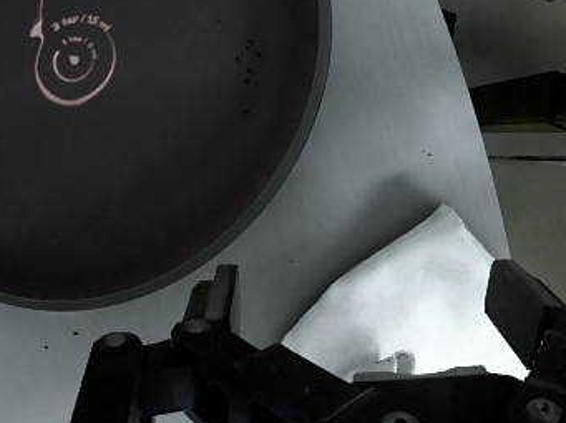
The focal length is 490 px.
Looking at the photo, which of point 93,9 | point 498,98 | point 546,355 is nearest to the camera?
point 546,355

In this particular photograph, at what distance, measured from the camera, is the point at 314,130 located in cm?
31.4

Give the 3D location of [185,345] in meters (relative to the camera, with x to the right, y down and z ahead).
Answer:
(-0.022, 0.030, 0.104)

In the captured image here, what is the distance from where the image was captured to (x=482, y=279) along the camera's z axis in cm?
30.7

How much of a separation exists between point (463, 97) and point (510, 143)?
1089mm

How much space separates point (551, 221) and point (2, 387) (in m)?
1.43

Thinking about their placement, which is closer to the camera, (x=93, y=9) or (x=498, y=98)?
(x=93, y=9)

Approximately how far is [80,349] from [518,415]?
32.1 cm

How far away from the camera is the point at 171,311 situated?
0.32 metres

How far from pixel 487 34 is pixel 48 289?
130.8 cm

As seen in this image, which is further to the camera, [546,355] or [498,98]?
[498,98]

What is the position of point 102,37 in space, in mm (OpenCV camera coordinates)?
(-117, -115, 292)

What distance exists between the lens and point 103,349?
102 millimetres

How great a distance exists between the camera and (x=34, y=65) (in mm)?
291

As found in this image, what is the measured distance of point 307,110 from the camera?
0.25 metres

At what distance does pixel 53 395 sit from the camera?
0.33 m

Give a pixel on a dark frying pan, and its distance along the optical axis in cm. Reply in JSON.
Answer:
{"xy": [117, 55], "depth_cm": 29.5}

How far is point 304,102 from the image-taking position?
257 mm
